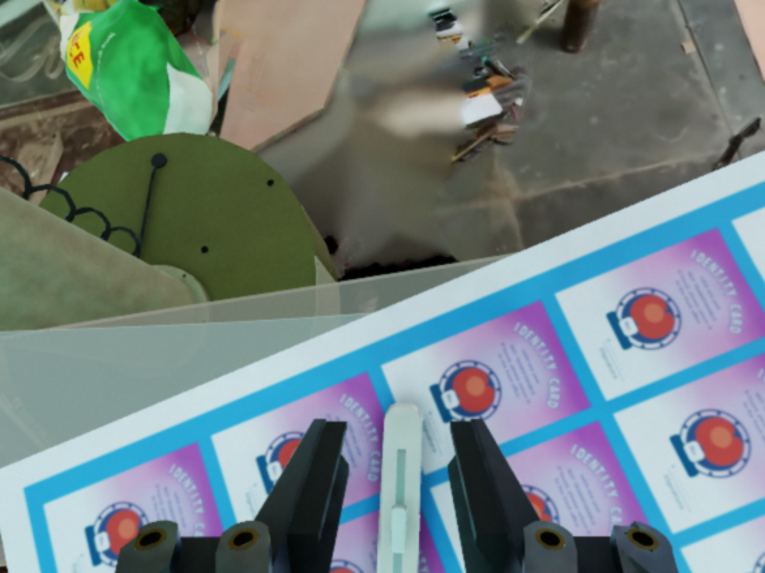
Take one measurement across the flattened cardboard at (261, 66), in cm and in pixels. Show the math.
Actual size ≈ 35.6 cm
Opposite edges: (218, 65), (341, 68)
Size in pixels = √((341 − 218)² + (68 − 65)²) = 123 px
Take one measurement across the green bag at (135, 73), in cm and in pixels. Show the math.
Actual size ≈ 27.5 cm
Opposite edges: (92, 103), (179, 44)
Size in pixels = √((179 − 92)² + (103 − 44)²) = 105 px
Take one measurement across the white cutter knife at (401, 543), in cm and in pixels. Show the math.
Actual size ≈ 1.7 cm
Opposite edges: (377, 543), (418, 544)
Size in pixels = √((418 − 377)² + (544 − 543)²) = 41 px
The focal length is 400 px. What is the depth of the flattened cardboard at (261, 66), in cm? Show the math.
Depth = focal length × actual size / size in pixels = 400 × 35.6 / 123 = 115.8 cm
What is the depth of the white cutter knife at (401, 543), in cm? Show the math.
Depth = focal length × actual size / size in pixels = 400 × 1.7 / 41 = 16.6 cm
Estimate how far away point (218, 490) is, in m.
0.182
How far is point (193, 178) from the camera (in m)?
0.711
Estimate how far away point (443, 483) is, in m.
0.174
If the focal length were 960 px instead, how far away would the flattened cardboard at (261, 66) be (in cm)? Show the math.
Depth = focal length × actual size / size in pixels = 960 × 35.6 / 123 = 277.9 cm
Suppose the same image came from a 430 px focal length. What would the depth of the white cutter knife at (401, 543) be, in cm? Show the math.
Depth = focal length × actual size / size in pixels = 430 × 1.7 / 41 = 17.8 cm
